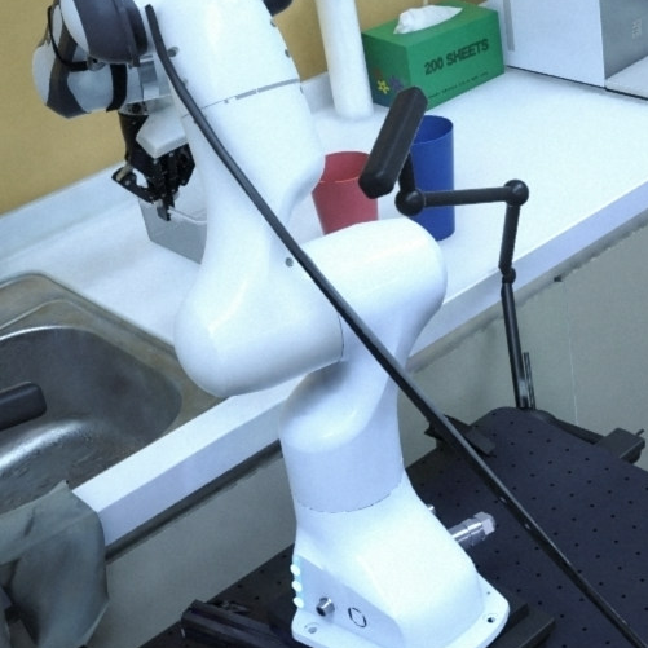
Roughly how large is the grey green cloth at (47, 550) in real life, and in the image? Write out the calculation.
Actual span ~ 15.1 cm
Endpoints: (20, 507), (96, 627)
Span in pixels = sqrt((96 - 20)**2 + (627 - 507)**2) = 142 px
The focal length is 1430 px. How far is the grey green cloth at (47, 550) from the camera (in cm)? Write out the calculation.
Depth = focal length * actual span / span in pixels = 1430 * 15.1 / 142 = 152.1 cm
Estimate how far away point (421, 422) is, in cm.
184.1
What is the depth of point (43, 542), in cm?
144.5
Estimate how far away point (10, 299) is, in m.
1.938
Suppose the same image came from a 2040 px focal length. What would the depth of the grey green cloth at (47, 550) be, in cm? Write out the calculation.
Depth = focal length * actual span / span in pixels = 2040 * 15.1 / 142 = 216.9 cm
